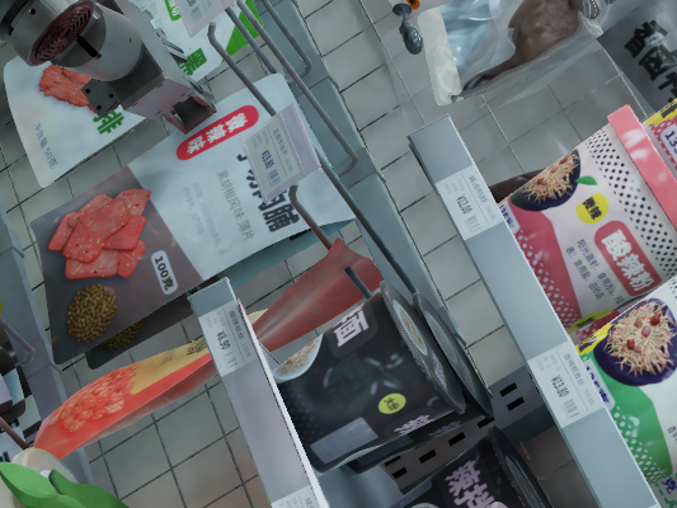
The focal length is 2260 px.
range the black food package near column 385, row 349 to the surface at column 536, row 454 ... 31 cm
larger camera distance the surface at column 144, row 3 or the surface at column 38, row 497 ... the surface at column 144, row 3
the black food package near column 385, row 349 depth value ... 137 cm
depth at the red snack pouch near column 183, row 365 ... 153 cm
